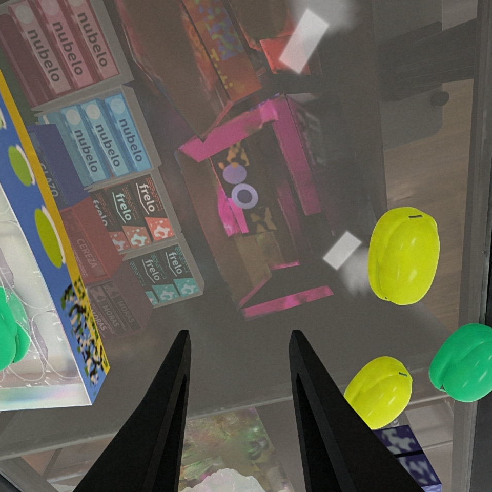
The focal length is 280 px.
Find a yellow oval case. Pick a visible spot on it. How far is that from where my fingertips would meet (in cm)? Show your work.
Where the fingertips would meet: at (240, 337), depth ≈ 11.6 cm
Yellow oval case: at (391, 258), depth ≈ 15.2 cm
Forward = object depth - fingertip depth = 15.2 - 11.6 = 3.6 cm
Right of the fingertips ≈ 8.2 cm
Down from the fingertips ≈ -3.0 cm
Total distance = √(forward² + right² + down²) = √(3.6² + 8.2² + (-3.0)²) = 9.4 cm
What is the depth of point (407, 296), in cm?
15.7
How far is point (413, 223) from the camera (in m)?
0.146
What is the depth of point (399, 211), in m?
0.155
